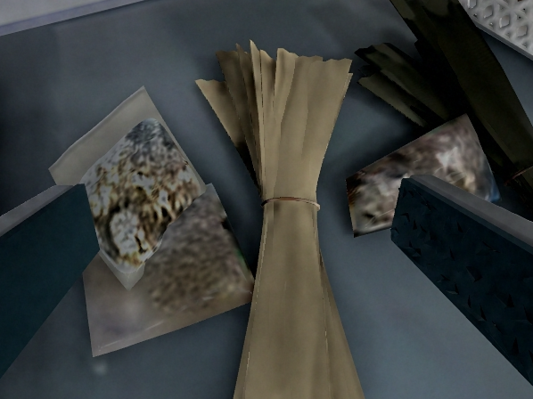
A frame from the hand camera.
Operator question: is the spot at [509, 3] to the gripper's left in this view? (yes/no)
no
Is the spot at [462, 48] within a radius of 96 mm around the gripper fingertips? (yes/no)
no
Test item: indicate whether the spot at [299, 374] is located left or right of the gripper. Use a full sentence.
Horizontally, the spot at [299, 374] is offset from the gripper to the right.
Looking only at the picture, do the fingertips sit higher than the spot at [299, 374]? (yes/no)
Yes.
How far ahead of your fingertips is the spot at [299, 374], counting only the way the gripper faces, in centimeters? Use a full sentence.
The remaining forward travel before the fingers are even with the spot at [299, 374] is 0.9 cm.
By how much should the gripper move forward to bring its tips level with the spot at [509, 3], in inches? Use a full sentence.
The remaining forward travel before the fingers are even with the spot at [509, 3] is 6.4 in.
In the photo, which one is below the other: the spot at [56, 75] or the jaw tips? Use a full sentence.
The jaw tips appear below the spot at [56, 75] in the photo.
